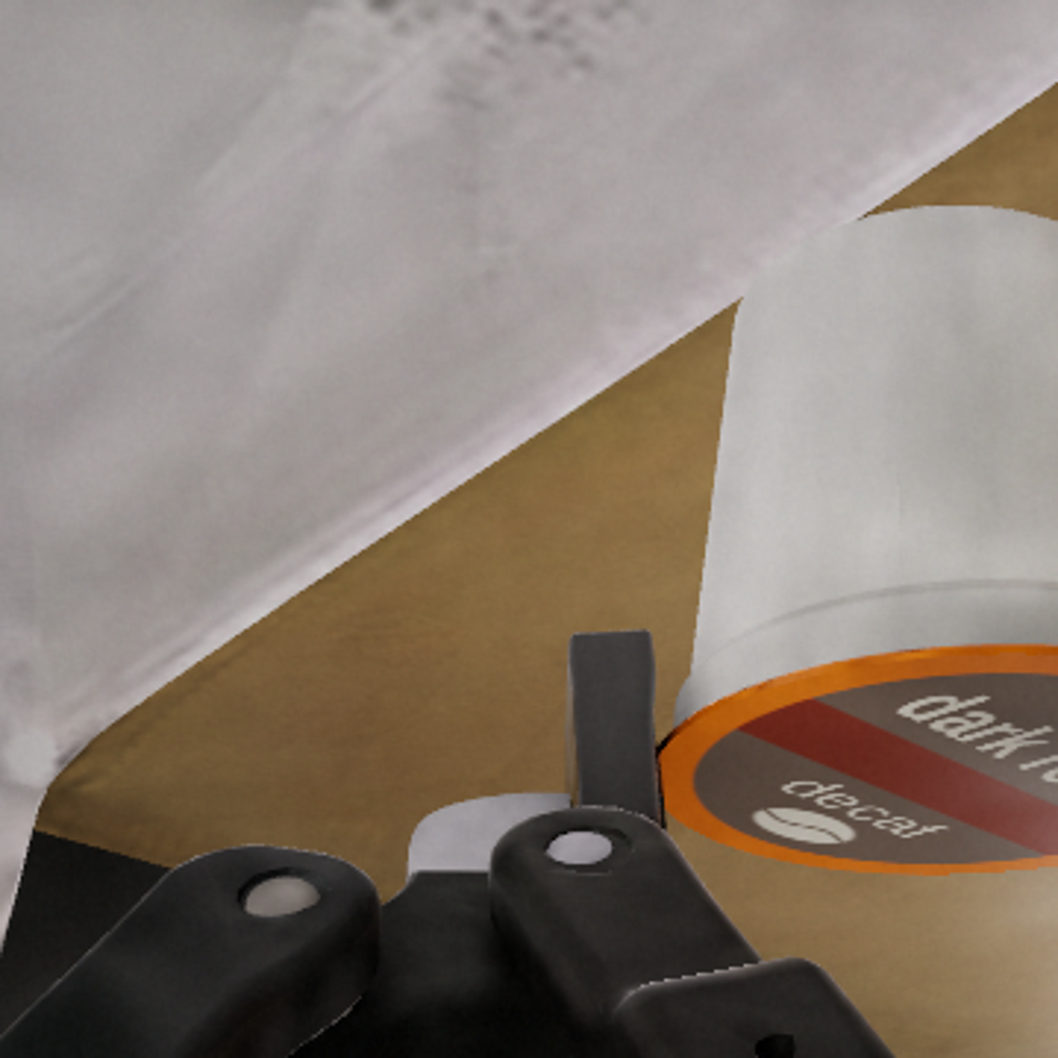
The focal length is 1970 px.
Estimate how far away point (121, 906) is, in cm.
69.3
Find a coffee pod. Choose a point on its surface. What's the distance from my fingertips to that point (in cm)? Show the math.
Where the fingertips would meet: at (929, 721), depth ≈ 17.3 cm
Coffee pod: at (944, 539), depth ≈ 14.3 cm
Forward = object depth - fingertip depth = 14.3 - 17.3 = -3.0 cm
Right of the fingertips ≈ -0.3 cm
Down from the fingertips ≈ -1.6 cm
Distance = √(forward² + right² + down²) = √((-3.0)² + (-0.3)² + (-1.6)²) = 3.4 cm
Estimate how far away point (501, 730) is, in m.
0.588
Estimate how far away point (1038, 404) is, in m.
0.150
